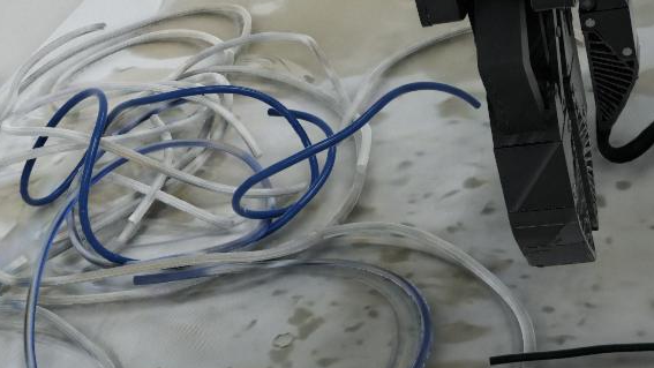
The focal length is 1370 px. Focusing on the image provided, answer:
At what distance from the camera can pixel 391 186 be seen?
74.2cm

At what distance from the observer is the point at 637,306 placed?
609 millimetres

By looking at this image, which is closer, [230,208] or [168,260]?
[168,260]

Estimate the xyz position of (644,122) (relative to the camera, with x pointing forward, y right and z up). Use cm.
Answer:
(73.1, 16.9, 3.3)

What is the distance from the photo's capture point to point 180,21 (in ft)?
3.270

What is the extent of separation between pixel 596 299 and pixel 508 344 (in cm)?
4.7

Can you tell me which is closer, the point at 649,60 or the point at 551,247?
the point at 551,247

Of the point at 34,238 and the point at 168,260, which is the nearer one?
the point at 168,260

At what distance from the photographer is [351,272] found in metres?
0.684

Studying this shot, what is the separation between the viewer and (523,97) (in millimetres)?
472

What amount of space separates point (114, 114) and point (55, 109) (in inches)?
5.12

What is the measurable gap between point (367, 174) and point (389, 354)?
0.515 ft

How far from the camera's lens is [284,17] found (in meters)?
0.957

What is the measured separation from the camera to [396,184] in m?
0.742

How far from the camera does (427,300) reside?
65.0 centimetres

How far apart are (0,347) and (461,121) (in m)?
0.281

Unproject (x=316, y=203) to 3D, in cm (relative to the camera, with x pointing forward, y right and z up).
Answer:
(74.6, -0.6, -1.1)
